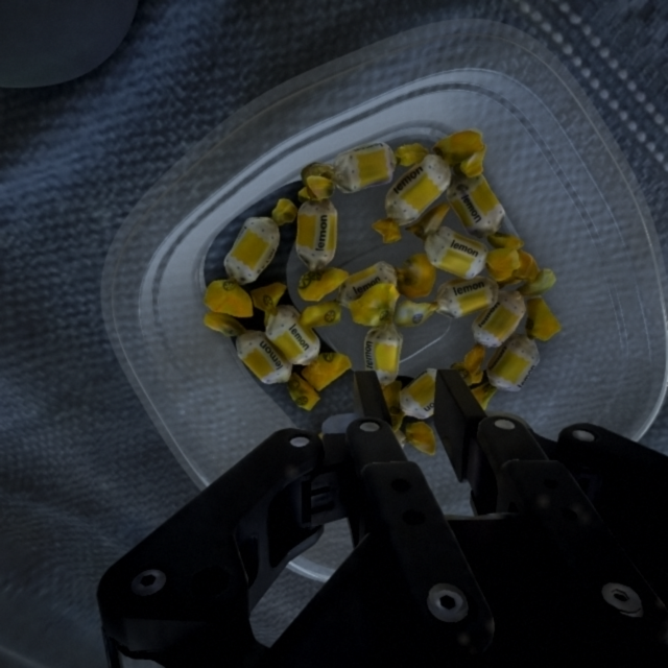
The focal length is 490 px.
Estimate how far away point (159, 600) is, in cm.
7.4
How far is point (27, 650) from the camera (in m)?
0.250
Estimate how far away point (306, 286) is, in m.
0.198
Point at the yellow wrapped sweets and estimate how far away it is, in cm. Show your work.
Location: (378, 154)
Opposite edges: (360, 145), (370, 186)
Size in the image = sqrt((370 - 360)^2 + (186 - 145)^2) = 42 px
Real size ≈ 1.5 cm
Depth = focal length * real size / size in the image = 490 * 1.5 / 42 = 17.5 cm
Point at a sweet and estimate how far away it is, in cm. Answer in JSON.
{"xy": [388, 356], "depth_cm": 20.0}
